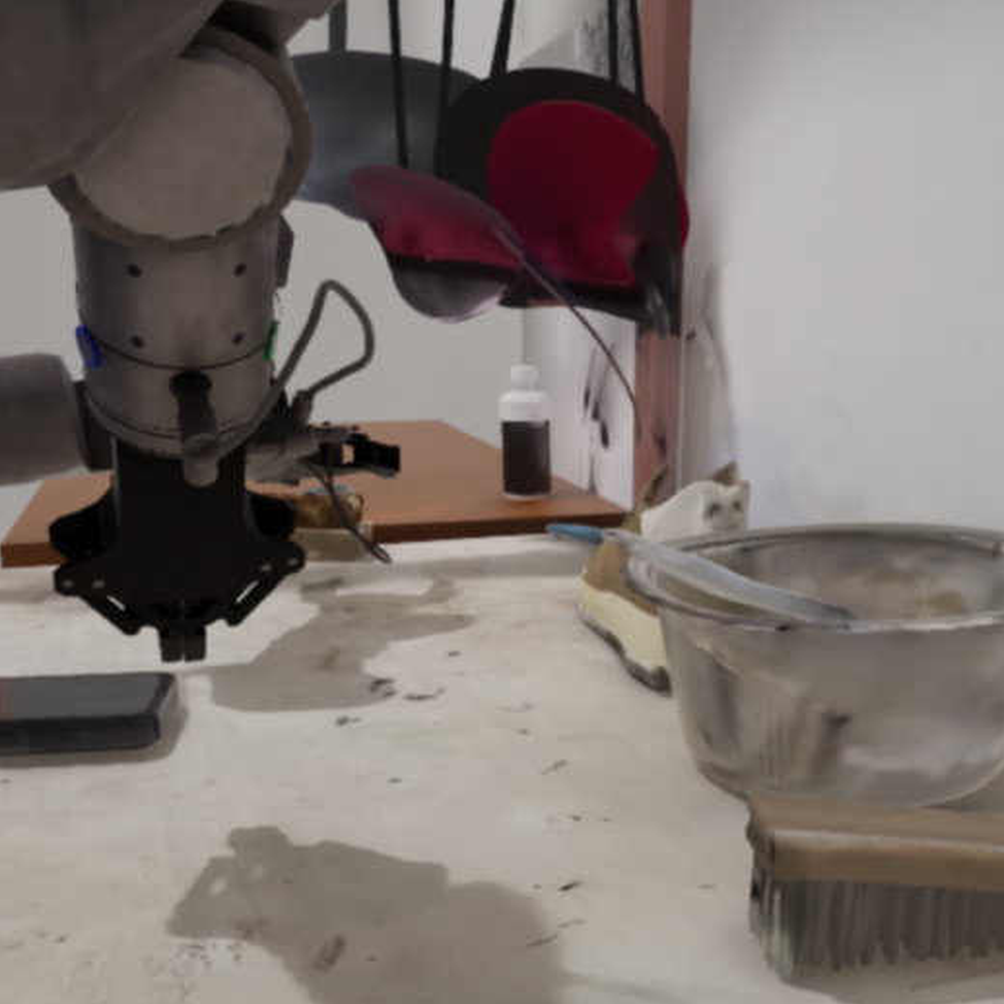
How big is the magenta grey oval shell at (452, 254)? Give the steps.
Physical size ≈ 11.4 cm
Opposite edges: (414, 171), (480, 314)
Apparent size = sqrt((480 - 414)^2 + (314 - 171)^2) = 157 px
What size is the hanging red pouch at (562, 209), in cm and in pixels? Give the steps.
Physical size ≈ 12.6 cm
Opposite edges: (550, 267), (585, 103)
Apparent size = sqrt((585 - 550)^2 + (267 - 103)^2) = 168 px
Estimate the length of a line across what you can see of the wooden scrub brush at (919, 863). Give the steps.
Physical size ≈ 4.9 cm
Opposite edges: (913, 955), (924, 807)
Apparent size = sqrt((924 - 913)^2 + (955 - 807)^2) = 148 px
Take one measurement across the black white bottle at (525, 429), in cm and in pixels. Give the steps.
Physical size ≈ 13.0 cm
Opposite edges: (525, 367), (525, 498)
Apparent size = 498 - 367 = 131 px
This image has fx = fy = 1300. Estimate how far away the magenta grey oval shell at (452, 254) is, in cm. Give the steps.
Depth = focal length * physical size / apparent size = 1300 * 11.4 / 157 = 94.4 cm
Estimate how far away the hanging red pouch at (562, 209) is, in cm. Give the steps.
Depth = focal length * physical size / apparent size = 1300 * 12.6 / 168 = 97.5 cm
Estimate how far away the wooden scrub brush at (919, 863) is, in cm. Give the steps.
Depth = focal length * physical size / apparent size = 1300 * 4.9 / 148 = 43.0 cm
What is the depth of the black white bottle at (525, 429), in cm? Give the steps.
Depth = focal length * physical size / apparent size = 1300 * 13.0 / 131 = 129.0 cm
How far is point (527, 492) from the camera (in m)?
1.300
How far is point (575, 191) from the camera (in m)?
0.994
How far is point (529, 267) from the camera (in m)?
1.011
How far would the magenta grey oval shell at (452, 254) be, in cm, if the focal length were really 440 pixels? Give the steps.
Depth = focal length * physical size / apparent size = 440 * 11.4 / 157 = 31.9 cm
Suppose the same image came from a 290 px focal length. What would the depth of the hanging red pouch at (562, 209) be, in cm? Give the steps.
Depth = focal length * physical size / apparent size = 290 * 12.6 / 168 = 21.8 cm
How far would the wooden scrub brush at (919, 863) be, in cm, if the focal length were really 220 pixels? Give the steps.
Depth = focal length * physical size / apparent size = 220 * 4.9 / 148 = 7.3 cm
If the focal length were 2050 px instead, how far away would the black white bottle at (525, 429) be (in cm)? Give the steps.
Depth = focal length * physical size / apparent size = 2050 * 13.0 / 131 = 203.4 cm
